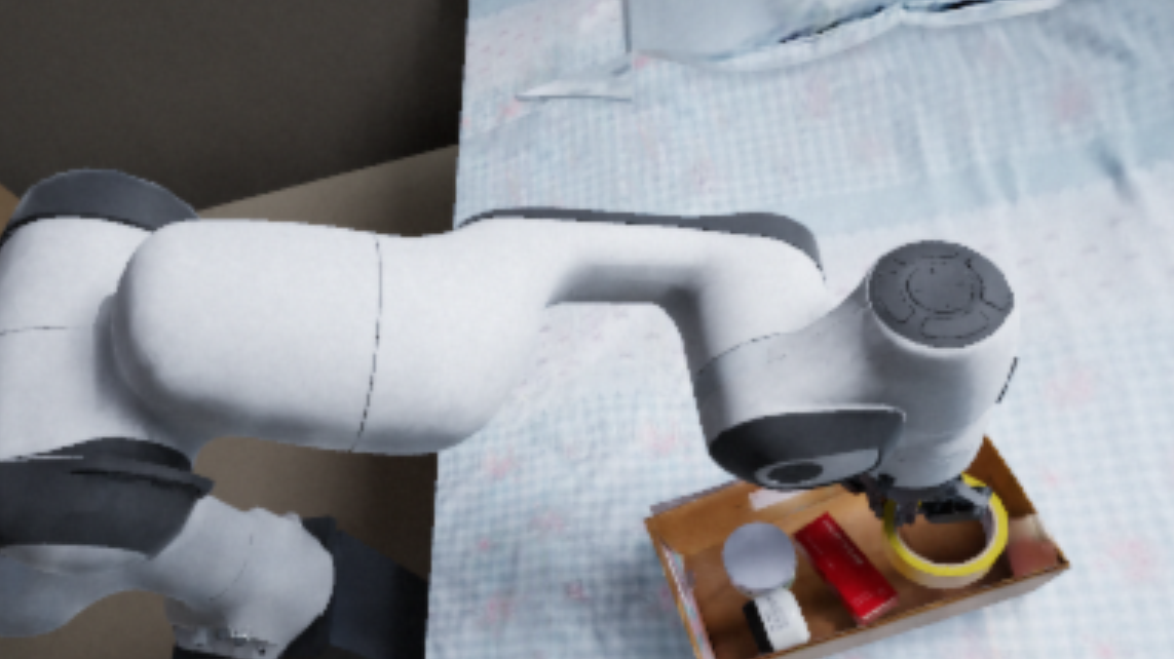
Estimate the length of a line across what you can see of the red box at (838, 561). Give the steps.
True span ≈ 10.1 cm
Opposite edges: (807, 524), (881, 612)
Apparent span = √((881 − 807)² + (612 − 524)²) = 115 px
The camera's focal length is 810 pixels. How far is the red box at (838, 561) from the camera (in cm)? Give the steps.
Depth = focal length × true span ÷ apparent span = 810 × 10.1 ÷ 115 = 71.1 cm
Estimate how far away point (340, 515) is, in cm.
165.4
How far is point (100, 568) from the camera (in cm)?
40.8
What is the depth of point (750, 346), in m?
0.47
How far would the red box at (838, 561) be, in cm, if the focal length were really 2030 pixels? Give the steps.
Depth = focal length × true span ÷ apparent span = 2030 × 10.1 ÷ 115 = 178.3 cm
